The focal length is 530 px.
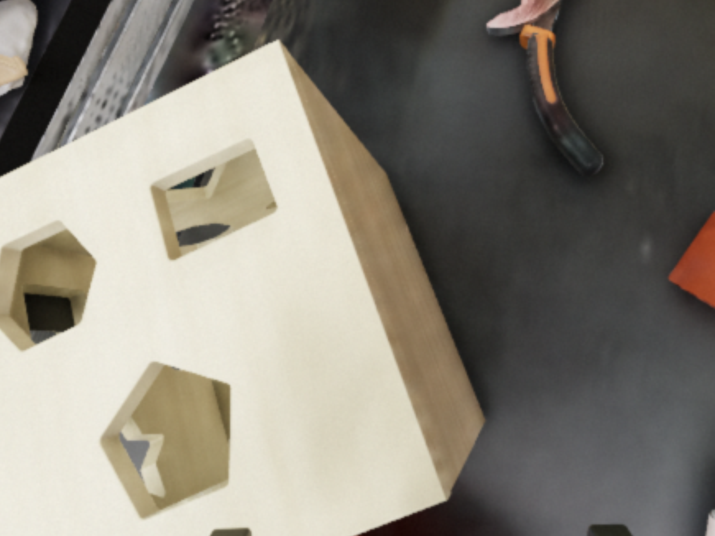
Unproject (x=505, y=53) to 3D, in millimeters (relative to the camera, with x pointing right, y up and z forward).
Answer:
(86, 123, 285)

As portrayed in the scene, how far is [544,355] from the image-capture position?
259 millimetres

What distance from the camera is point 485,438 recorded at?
0.263 m

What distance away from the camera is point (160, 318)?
16.4cm

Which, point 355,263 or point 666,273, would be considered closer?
point 355,263

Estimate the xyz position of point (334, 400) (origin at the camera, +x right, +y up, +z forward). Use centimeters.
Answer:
(-0.5, -3.4, 14.4)

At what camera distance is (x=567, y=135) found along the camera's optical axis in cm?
25.2

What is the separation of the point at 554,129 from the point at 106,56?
0.822 ft

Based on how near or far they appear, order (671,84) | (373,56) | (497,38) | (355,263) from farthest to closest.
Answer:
(373,56), (497,38), (671,84), (355,263)

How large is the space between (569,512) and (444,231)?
14.7 centimetres

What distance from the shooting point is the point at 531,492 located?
0.830 ft

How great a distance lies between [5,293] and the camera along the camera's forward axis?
189 millimetres

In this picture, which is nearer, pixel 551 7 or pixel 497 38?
pixel 551 7

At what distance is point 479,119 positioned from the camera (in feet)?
0.935

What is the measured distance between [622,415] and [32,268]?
0.856 ft

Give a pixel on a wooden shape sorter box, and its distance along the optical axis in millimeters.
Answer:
(272, 385), 150 millimeters

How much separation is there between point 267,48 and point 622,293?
0.652 feet

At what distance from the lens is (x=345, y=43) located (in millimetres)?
318
